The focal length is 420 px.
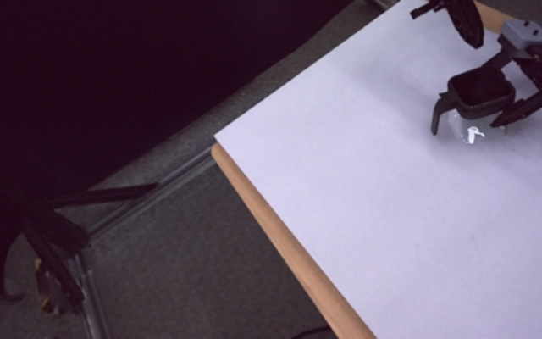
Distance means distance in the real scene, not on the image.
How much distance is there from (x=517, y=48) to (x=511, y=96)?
0.07 meters

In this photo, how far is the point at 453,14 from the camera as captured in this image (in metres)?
0.57

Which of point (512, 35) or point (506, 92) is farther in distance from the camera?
point (506, 92)

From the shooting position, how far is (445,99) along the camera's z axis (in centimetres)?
59.2

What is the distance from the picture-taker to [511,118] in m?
0.57

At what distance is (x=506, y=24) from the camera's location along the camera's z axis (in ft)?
1.72

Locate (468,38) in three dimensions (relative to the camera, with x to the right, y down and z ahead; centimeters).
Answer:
(27.8, -18.4, 58.6)

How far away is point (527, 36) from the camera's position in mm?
507

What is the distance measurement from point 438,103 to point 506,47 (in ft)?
0.36

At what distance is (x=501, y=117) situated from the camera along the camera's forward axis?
57.5 centimetres

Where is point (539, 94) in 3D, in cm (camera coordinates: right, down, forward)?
(35.2, -9.9, 54.8)

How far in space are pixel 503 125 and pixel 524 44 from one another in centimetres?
12.2

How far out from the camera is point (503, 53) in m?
0.60

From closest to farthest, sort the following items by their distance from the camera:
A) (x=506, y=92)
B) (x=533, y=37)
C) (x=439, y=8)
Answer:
(x=533, y=37) < (x=506, y=92) < (x=439, y=8)

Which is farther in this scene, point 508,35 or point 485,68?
point 485,68

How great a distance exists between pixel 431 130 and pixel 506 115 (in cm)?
11.0

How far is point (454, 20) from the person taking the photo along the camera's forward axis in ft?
1.90
